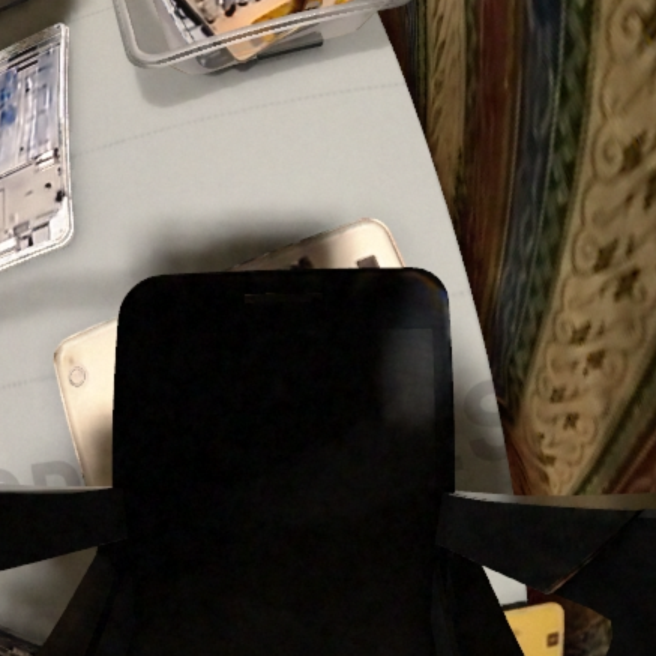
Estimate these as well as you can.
### How far is the black phone at (291,427) from me, looking through this camera, in millimetres? Just the number.
80

### Looking at this photo, what's the depth of the spot at (455,361), in millimetres? Just the number.
171

### Relative to the camera, is the spot at (57,291) farther off than the spot at (263,464)? Reply YES or NO.
YES

### what is distance of the spot at (143,437) to the camera
Report lengths in millimetres. Just the number.
78

### Could you estimate how far the spot at (323,581) is from the camera, in millimetres? Just the number.
74

### What depth would a depth sensor at the camera report for the spot at (195,371), in millimetres? Just the number.
81

### Estimate depth: the spot at (267,212). Report lengths in millimetres. Just the number.
183

